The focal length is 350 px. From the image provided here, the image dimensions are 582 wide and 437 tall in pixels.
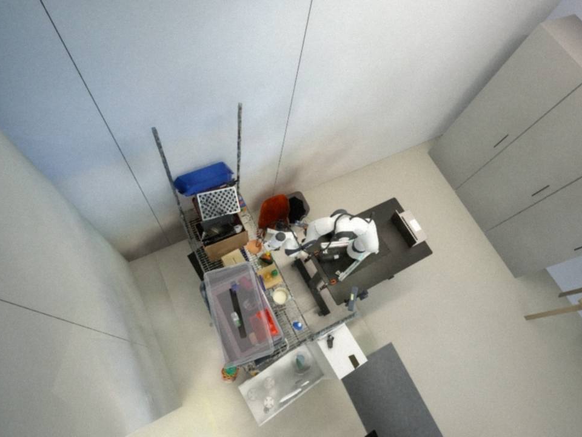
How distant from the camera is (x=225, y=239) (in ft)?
8.58

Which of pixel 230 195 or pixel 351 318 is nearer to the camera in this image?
pixel 351 318

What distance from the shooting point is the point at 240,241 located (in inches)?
107.69

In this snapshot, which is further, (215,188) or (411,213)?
(411,213)

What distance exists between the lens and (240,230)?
266.3 centimetres

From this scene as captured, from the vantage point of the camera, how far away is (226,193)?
2.65 meters

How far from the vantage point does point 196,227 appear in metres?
2.64

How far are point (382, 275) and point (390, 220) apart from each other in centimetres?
51.8

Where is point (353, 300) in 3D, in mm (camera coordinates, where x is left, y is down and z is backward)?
(-430, 559, -2391)

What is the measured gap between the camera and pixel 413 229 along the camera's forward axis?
3073mm

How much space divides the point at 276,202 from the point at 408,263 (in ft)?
4.36

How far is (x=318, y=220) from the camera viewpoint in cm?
229.7

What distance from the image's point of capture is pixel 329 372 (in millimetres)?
2576

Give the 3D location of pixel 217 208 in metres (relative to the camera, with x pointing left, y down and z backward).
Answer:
(0.552, -0.075, -2.625)

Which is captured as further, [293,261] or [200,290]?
[293,261]

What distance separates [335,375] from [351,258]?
2.962 feet

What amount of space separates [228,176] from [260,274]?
2.509 ft

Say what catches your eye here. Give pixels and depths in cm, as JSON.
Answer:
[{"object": "blue plastic bin", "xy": [182, 183], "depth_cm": 247.1}, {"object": "calibration board", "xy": [219, 204], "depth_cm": 263.1}]
